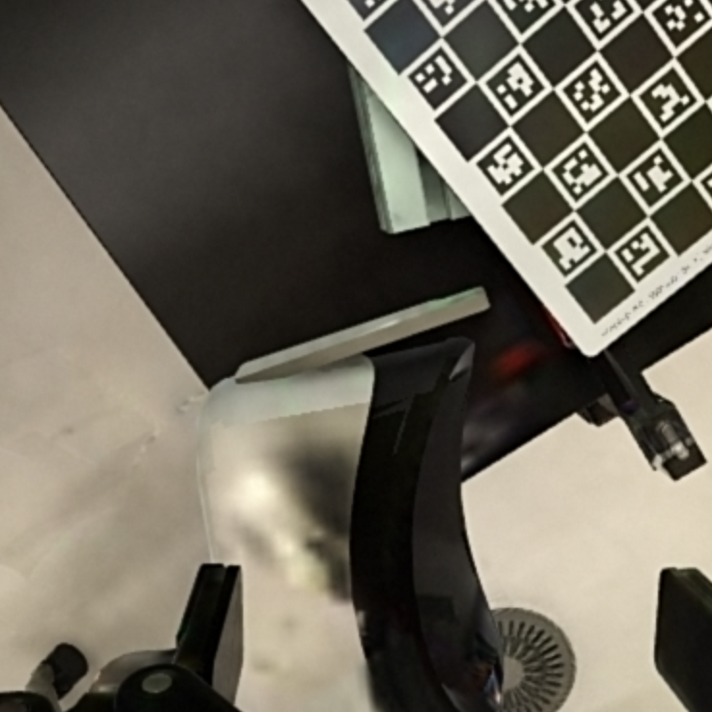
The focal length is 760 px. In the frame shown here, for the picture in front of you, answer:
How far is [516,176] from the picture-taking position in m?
0.28

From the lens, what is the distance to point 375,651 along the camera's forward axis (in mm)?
284

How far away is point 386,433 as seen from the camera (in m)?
0.28

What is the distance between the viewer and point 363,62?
27.3 cm

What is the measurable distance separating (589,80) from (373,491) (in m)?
0.17

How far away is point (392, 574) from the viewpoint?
0.910ft

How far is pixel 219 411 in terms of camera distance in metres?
0.28

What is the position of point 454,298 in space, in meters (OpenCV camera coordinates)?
(0.037, -0.022, 0.295)

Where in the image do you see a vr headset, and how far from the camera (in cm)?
[361,475], 27.7 cm

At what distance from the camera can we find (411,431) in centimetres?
27.8

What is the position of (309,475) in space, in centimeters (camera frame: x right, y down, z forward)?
(-1.7, 4.3, 27.4)

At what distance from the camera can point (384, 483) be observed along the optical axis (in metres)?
0.28

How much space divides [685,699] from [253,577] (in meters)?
0.17

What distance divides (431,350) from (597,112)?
10.9 cm

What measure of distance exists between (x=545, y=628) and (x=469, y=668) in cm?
96.2
